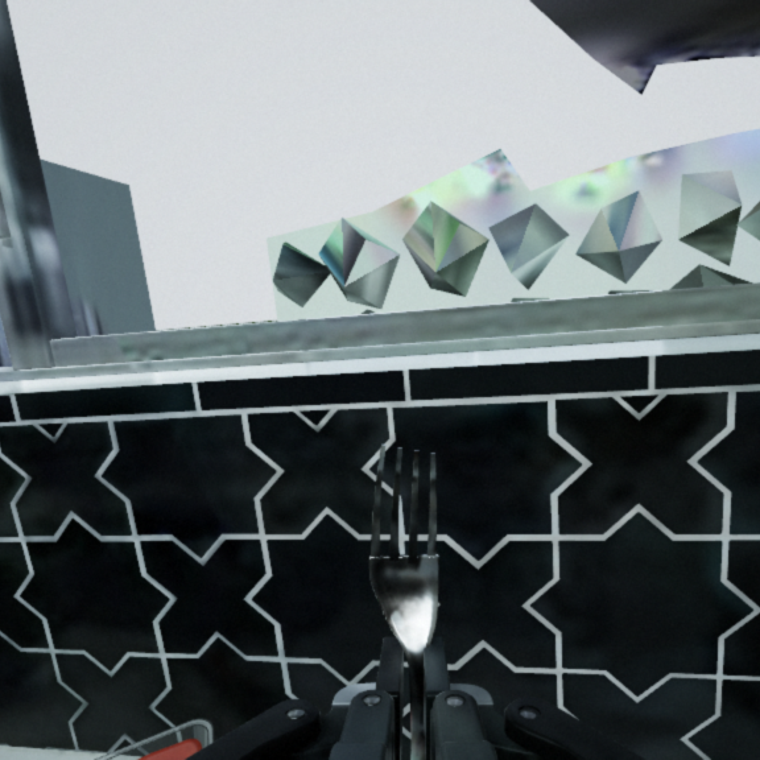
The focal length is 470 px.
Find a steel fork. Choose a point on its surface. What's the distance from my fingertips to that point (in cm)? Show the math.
Where the fingertips would meet: pixel (413, 667), depth ≈ 16.6 cm
Steel fork: pixel (405, 587), depth ≈ 16.6 cm
Ahead = object depth - fingertip depth = 16.6 - 16.6 = 0.0 cm
Right of the fingertips ≈ -0.3 cm
Down from the fingertips ≈ -2.8 cm
Total distance = √(ahead² + right² + down²) = √(0.0² + (-0.3)² + (-2.8)²) = 2.8 cm
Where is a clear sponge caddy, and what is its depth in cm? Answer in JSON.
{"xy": [201, 726], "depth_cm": 36.9}
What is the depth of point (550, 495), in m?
0.316
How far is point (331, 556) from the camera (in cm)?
34.9
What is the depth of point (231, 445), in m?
0.343
